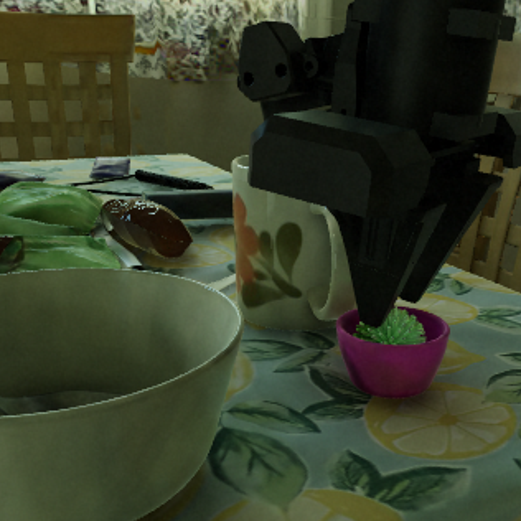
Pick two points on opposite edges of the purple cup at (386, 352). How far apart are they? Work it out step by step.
True size ≈ 5.2 cm
Edges: (341, 352), (444, 352)
Apparent size = 444 - 341 = 103 px
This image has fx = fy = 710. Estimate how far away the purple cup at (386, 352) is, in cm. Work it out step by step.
Distance from the camera = focal length * true size / apparent size = 710 * 5.2 / 103 = 35.8 cm
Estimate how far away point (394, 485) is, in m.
0.292
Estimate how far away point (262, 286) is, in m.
0.433
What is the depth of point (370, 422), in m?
0.342
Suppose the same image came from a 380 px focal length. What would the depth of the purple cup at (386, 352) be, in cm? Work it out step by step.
Distance from the camera = focal length * true size / apparent size = 380 * 5.2 / 103 = 19.2 cm
